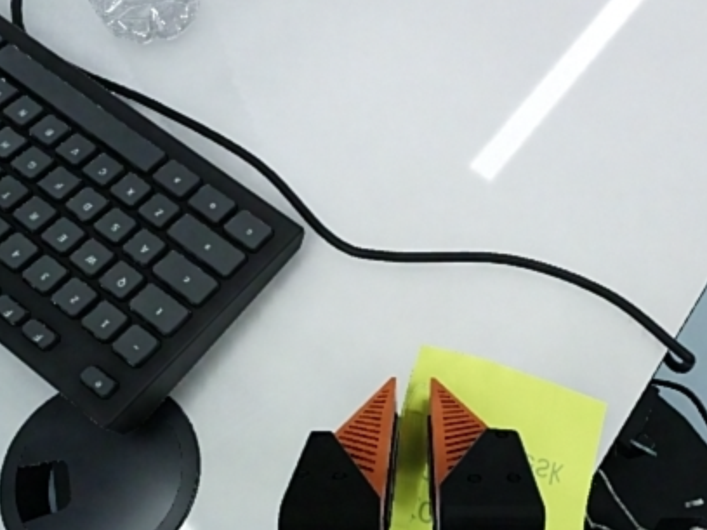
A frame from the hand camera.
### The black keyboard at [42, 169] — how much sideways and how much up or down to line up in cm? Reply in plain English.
18.3 centimeters to the left and 5.6 centimeters up in the tool frame.

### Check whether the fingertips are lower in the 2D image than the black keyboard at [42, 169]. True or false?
True.

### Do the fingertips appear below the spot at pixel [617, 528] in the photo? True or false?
False.

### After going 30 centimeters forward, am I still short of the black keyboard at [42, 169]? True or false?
False

